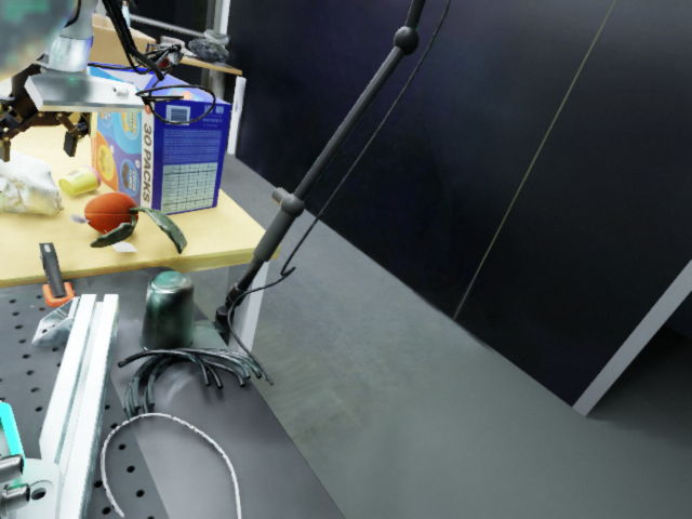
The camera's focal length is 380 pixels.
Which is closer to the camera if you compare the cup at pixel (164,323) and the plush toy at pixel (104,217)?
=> cup
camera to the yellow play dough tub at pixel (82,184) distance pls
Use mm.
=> 749
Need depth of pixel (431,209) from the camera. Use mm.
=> 2155
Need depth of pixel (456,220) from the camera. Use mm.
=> 2056
